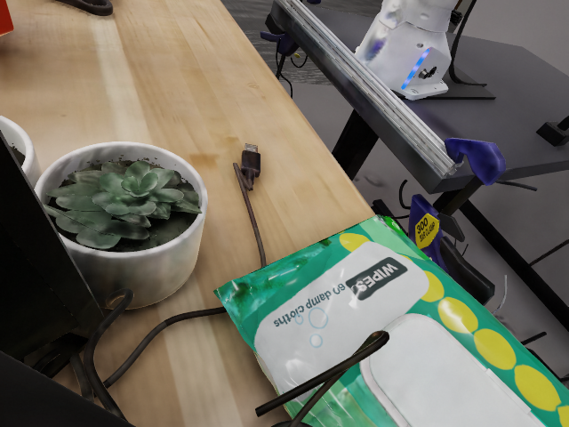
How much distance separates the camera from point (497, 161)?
408 mm

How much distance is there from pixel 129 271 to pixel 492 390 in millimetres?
193

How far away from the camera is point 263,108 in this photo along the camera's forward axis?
367 millimetres

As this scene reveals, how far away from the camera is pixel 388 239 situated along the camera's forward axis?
255 mm

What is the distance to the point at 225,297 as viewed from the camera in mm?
176

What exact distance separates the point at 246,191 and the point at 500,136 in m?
0.593

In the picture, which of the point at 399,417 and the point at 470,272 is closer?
the point at 399,417

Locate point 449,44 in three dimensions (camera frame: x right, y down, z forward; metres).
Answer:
(0.504, -0.518, 1.001)

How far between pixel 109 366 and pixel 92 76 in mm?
274

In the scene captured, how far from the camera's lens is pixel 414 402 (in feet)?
0.548

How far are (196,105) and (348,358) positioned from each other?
28.7 centimetres

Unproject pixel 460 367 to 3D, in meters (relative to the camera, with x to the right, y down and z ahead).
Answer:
(0.095, 0.084, 0.178)

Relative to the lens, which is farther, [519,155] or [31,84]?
[519,155]

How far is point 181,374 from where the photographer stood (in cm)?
17.3

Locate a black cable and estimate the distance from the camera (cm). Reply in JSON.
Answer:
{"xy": [252, 170], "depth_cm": 28.0}

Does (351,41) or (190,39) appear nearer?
(190,39)

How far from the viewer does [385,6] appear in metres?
0.565

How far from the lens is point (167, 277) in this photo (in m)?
0.176
